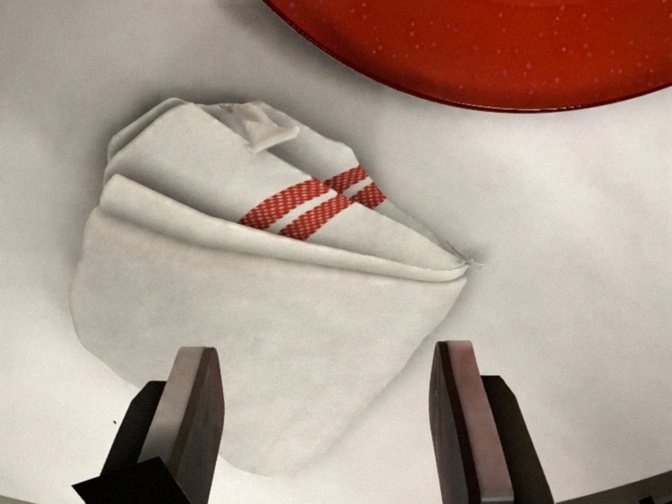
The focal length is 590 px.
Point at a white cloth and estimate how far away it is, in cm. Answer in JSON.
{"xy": [215, 234], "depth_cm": 22.9}
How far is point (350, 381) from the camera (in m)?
0.286
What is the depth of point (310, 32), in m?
0.197
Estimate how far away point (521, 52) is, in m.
0.204
